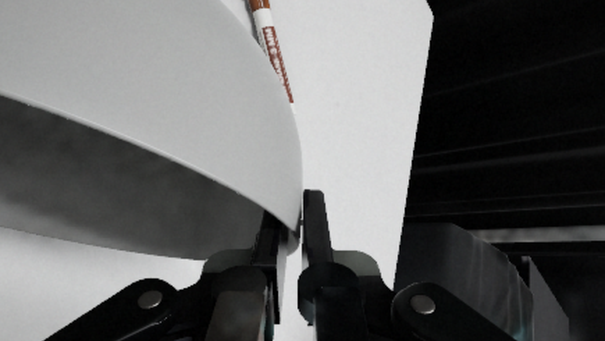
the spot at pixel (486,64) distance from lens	98.9 centimetres
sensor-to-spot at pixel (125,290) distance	8.3 centimetres
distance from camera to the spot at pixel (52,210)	19.8 centimetres
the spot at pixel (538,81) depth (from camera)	102.2 centimetres
